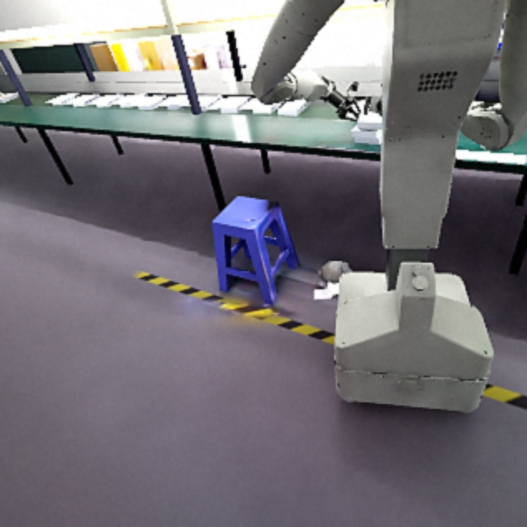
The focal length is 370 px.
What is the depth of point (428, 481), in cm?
119.9
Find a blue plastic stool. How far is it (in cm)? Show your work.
Pixel: (255, 215)
Endpoints: (250, 197), (261, 294)
Size in pixels = sqrt((261 - 250)**2 + (294 - 197)**2) = 98 px
Physical size ~ 49.2 cm
Distance from the camera = focal length * physical size / size in pixels = 370 * 49.2 / 98 = 185.8 cm
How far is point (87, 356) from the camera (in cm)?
181.2
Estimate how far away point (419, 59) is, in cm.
70.2
